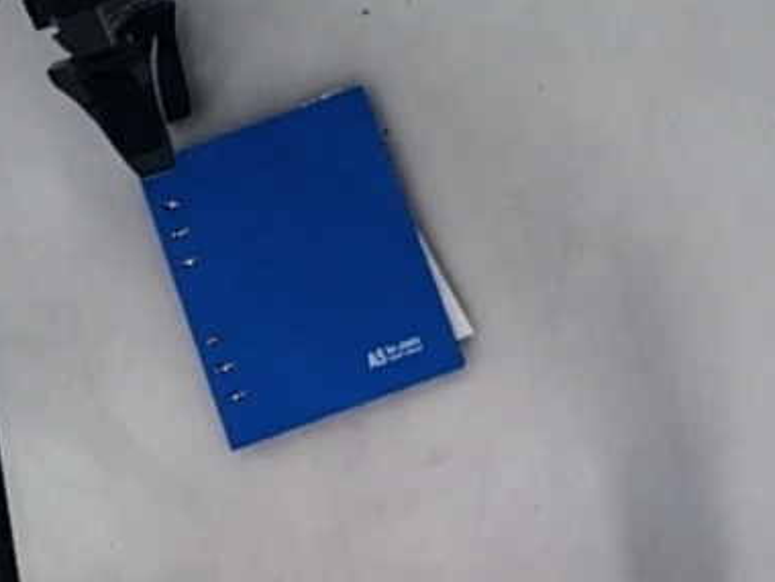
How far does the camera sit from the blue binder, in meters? 0.594 metres
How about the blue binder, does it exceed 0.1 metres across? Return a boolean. True
